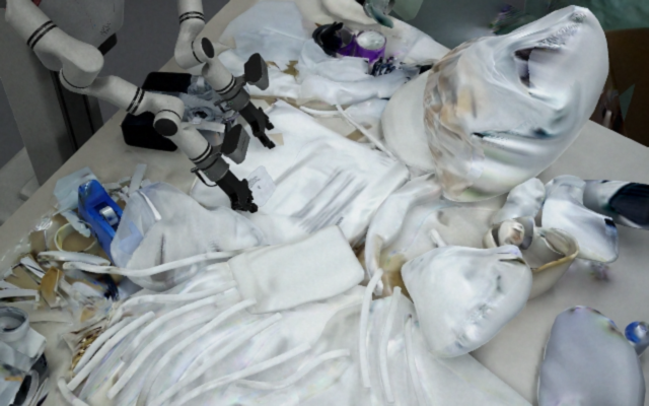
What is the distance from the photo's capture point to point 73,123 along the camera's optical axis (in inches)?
90.95

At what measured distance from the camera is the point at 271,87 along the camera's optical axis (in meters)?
2.244

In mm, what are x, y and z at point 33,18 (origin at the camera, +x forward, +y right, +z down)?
(1653, -593, -375)

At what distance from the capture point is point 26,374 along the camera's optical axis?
1.610 m

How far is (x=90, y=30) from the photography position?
1.926 metres

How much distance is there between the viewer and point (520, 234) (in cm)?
181.6

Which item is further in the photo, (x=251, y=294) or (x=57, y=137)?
(x=57, y=137)

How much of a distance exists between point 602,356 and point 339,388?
20.97 inches

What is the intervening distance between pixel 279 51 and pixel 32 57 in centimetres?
67.8

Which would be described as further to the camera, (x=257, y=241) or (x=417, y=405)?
(x=257, y=241)

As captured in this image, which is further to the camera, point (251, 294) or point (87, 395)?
point (251, 294)

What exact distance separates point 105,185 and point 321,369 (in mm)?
749

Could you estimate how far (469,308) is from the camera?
1.629 metres

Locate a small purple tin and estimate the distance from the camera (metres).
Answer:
[366, 39], 2.347 metres

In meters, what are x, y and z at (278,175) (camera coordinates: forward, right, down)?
(2.063, -0.117, -0.071)

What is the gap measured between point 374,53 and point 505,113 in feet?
2.170

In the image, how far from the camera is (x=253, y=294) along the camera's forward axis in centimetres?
177.9

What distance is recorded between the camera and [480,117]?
181.1 cm
